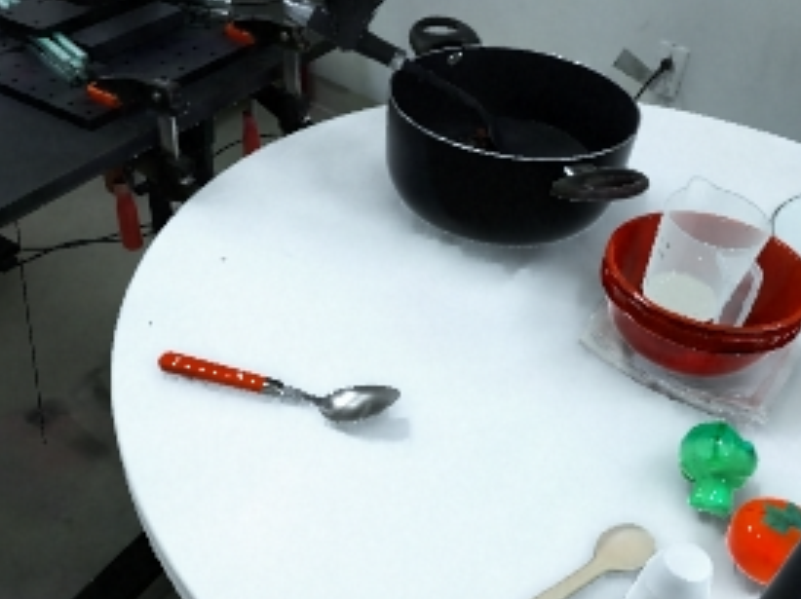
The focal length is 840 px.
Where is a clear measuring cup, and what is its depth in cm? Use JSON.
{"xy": [714, 226], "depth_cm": 69.9}
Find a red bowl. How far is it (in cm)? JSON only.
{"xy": [714, 360], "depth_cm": 63.7}
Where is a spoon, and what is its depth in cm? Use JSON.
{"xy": [331, 410], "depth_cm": 62.9}
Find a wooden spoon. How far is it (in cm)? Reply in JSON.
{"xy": [629, 553], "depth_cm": 55.2}
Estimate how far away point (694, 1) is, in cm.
176.1
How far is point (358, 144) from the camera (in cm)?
93.5
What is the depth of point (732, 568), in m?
0.552
